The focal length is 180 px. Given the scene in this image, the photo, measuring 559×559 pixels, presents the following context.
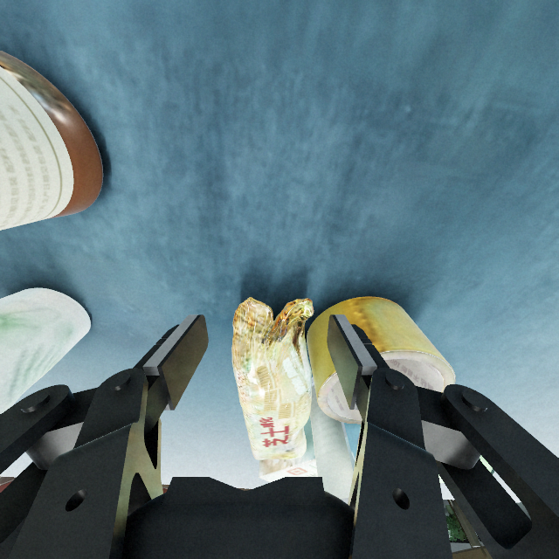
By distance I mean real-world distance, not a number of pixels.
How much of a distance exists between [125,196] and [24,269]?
0.109 meters

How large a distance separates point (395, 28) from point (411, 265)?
0.123m

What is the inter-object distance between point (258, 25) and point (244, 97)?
24 millimetres

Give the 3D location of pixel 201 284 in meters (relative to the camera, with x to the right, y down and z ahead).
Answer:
(-0.061, 0.004, 0.145)

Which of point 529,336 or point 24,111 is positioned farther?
point 529,336

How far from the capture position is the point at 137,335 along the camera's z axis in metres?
0.173

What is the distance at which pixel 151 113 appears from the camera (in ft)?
0.308

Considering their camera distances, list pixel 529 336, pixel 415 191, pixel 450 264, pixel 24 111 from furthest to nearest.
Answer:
pixel 529 336 > pixel 450 264 > pixel 415 191 > pixel 24 111

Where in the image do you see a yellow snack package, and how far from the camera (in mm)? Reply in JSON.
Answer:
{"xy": [268, 376], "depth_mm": 121}

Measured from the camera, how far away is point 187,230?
4.86 inches

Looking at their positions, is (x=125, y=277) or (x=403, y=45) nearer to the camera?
(x=403, y=45)

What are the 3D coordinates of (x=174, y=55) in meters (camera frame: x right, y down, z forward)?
(-0.048, -0.102, 0.084)

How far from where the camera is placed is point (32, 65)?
8.6cm

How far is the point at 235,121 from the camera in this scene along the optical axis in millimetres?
96

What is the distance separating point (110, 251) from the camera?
0.131 m

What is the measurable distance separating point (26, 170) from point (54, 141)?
0.71 inches

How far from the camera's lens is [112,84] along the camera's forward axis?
3.49 inches

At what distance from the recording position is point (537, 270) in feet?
0.453
